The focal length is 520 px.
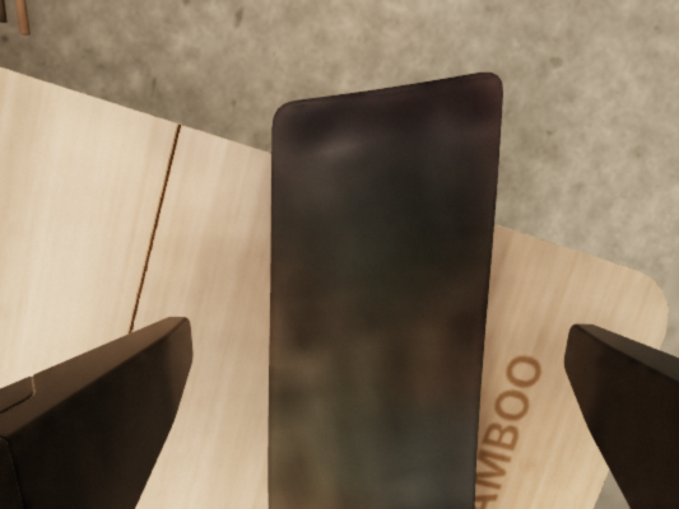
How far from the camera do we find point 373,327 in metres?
0.115

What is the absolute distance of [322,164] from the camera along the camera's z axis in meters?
0.110

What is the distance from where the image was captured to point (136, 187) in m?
0.136

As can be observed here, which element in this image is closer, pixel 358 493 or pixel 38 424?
pixel 38 424

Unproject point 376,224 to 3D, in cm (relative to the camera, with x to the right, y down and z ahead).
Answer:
(0.8, -0.6, 11.2)

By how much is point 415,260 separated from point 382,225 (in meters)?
0.010

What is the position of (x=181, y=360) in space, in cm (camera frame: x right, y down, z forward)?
(-3.1, 2.1, 10.3)

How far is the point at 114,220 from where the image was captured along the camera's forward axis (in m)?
0.138

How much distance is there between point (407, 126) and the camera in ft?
0.355

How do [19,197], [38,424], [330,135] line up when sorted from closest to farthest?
[38,424], [330,135], [19,197]

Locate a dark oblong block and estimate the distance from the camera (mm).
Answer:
[409, 312], 115 mm

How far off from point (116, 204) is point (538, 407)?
12.8 cm

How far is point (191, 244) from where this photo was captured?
139 millimetres

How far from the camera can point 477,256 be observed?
113 mm

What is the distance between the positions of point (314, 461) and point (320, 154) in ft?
0.230

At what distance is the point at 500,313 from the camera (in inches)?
5.54

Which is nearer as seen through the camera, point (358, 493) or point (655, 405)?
point (655, 405)

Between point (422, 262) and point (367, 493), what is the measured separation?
56 mm
